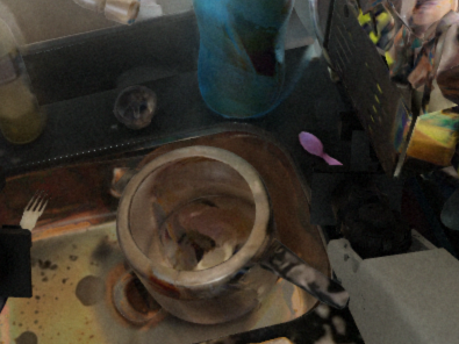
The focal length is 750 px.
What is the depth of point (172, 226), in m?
1.125
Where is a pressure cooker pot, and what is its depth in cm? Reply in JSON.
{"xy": [178, 208], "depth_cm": 113.9}
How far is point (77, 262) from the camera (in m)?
1.113
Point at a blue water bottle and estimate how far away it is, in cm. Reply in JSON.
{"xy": [229, 61], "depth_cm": 95.3}
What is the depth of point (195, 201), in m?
1.140
